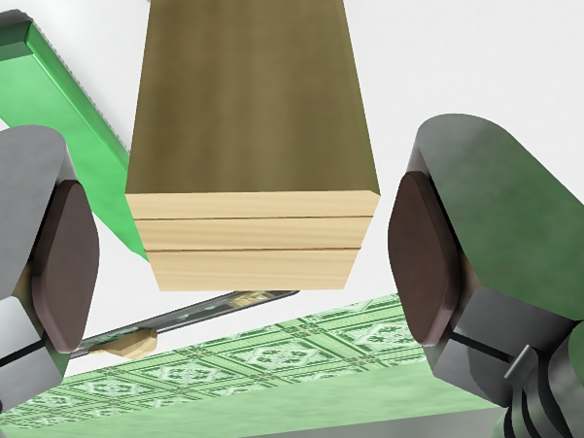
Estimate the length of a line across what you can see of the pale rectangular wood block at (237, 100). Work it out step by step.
Actual size ≈ 4.6 cm
Edge pixels: (137, 101), (362, 99)
Apparent size = √((362 − 137)² + (101 − 99)²) = 225 px
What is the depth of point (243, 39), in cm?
11.9
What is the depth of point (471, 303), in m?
0.089
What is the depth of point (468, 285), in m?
0.089
